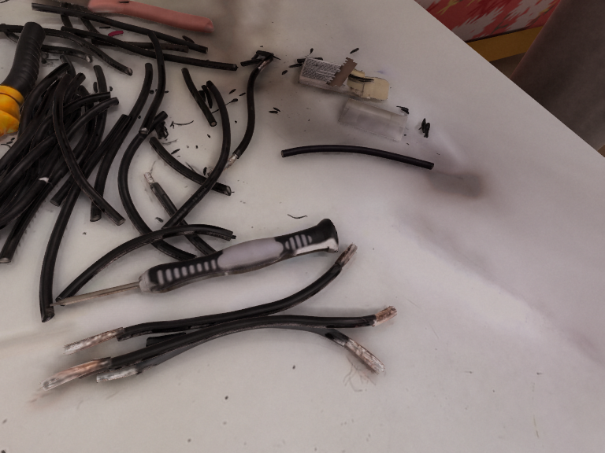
(1) Can you tell how far point column 180, row 264 is from the camera?
A. 12.5 inches
B. 22.3 inches
C. 7.0 inches
Solution: C.
(2) what depth is point column 126, row 47 at
A. 17.7 inches
B. 11.0 inches
C. 46.1 inches
D. 28.6 inches
Solution: B.
(3) depth from camera for point column 580, row 22
A. 18.0 inches
B. 59.4 inches
C. 107.9 inches
D. 32.7 inches
Solution: A.
